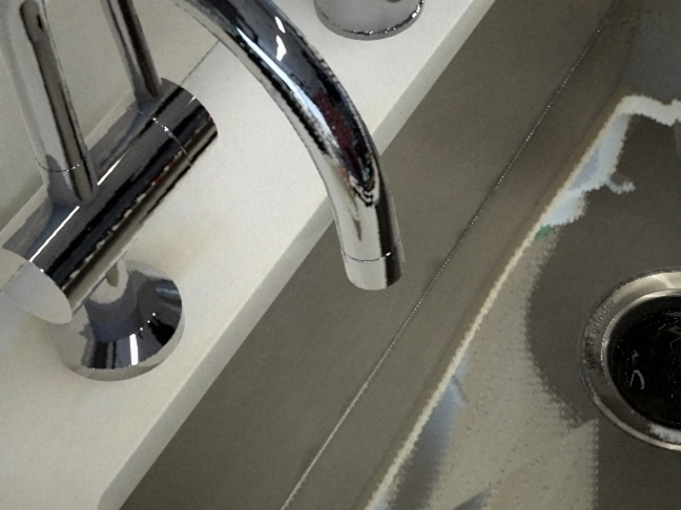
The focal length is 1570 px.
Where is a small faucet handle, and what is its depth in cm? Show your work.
Location: (135, 63)
Opposite edges: (111, 34), (140, 23)
Apparent size = sqrt((140 - 111)**2 + (34 - 23)**2) = 31 px
True size ~ 1.1 cm
Distance from the camera = focal length * true size / apparent size = 1570 * 1.1 / 31 = 55.7 cm
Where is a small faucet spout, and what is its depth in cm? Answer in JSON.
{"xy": [310, 78], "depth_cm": 40.4}
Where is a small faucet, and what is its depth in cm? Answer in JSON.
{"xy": [79, 252], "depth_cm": 54.0}
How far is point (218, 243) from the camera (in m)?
0.637
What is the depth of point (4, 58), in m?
0.492
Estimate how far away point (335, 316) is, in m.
0.723
